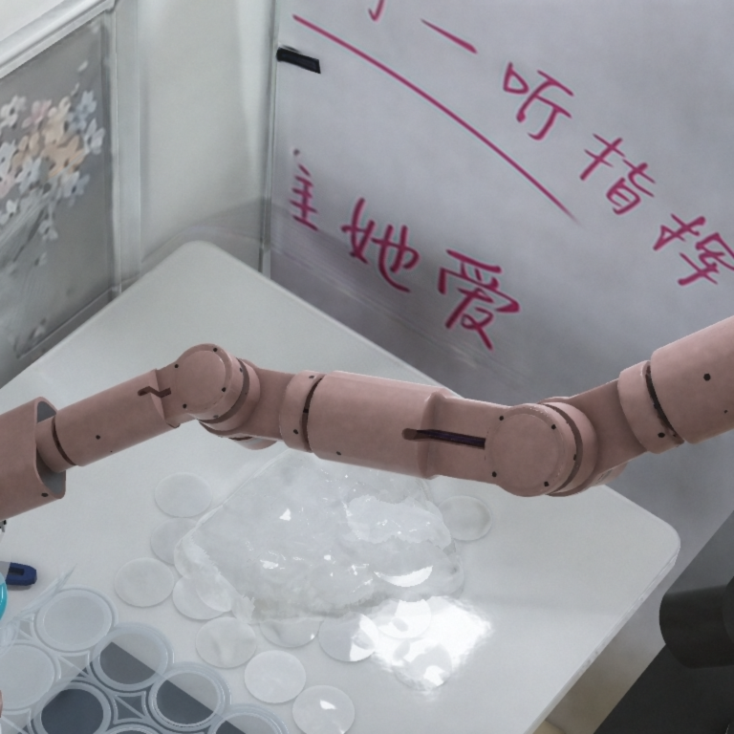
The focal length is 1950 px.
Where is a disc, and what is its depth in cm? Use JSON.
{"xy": [313, 719], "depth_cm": 164.5}
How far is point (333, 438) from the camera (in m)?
1.423
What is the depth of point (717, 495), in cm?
201.4
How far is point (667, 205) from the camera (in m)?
1.774
